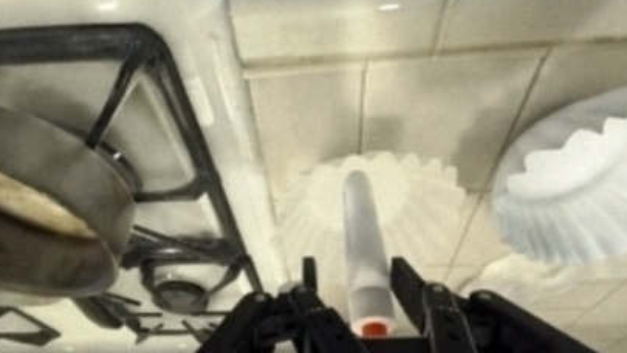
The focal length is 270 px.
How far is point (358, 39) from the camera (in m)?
0.164
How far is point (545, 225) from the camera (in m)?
0.231
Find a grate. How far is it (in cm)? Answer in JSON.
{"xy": [42, 338], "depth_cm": 48.5}
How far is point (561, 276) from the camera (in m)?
0.301
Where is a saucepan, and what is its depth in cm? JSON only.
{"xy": [27, 180], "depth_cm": 14.5}
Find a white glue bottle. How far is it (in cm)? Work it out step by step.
Location: (361, 200)
Edge pixels: (343, 233), (380, 230)
Size in pixels = sqrt((380 - 343)**2 + (233 - 230)**2) = 37 px
Physical size ~ 2.6 cm
Depth = focal length * physical size / size in pixels = 270 * 2.6 / 37 = 19.0 cm
